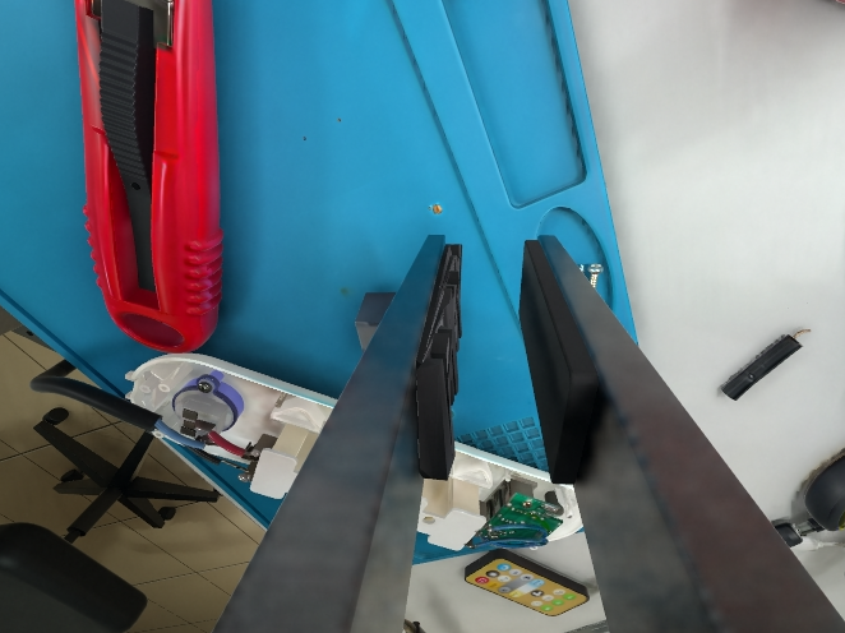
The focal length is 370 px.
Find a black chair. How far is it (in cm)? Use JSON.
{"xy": [40, 599], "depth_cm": 93.8}
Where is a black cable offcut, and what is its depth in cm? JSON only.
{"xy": [789, 345], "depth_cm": 14.7}
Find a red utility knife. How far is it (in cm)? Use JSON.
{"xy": [166, 12], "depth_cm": 8.8}
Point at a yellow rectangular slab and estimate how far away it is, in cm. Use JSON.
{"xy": [535, 580], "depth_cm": 24.5}
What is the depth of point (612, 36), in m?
0.10
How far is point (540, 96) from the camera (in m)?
0.11
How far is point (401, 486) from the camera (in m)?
0.04
